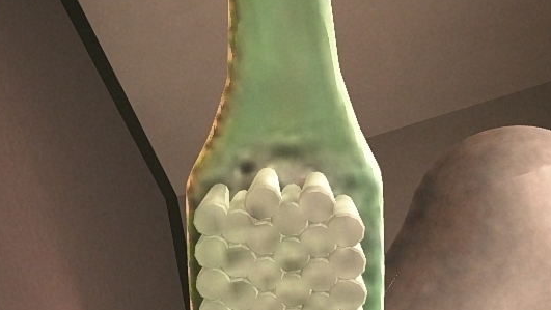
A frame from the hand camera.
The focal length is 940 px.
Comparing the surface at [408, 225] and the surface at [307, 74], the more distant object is the surface at [408, 225].
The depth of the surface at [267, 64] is 14.5 cm.
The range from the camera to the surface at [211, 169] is 15.1 cm.
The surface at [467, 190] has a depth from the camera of 45.7 cm.
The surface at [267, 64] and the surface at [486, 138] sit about 35.2 cm from each other.
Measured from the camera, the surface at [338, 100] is 14.6 cm away.
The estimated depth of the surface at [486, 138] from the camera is 47.9 cm.
